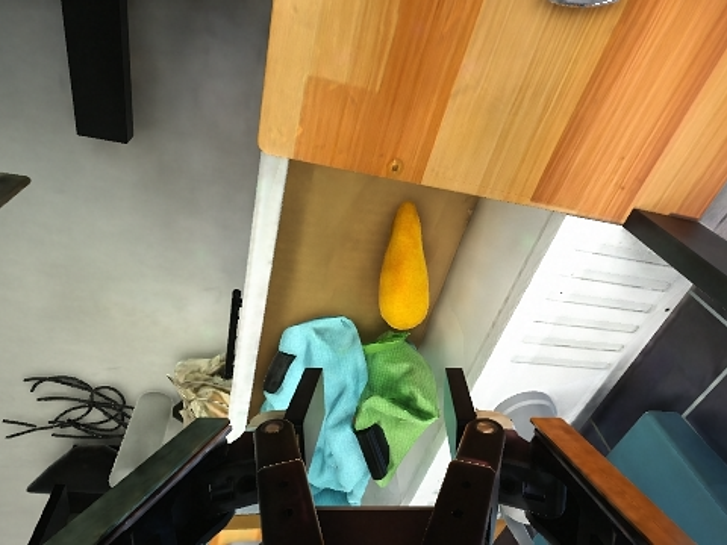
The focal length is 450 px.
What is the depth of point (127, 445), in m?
0.915
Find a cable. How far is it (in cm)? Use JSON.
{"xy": [123, 406], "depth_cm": 102.4}
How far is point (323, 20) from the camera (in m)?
0.169
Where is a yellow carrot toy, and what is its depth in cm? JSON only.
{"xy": [399, 305], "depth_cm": 33.7}
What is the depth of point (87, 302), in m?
0.868
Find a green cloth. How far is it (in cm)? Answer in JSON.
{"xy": [383, 445], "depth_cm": 35.1}
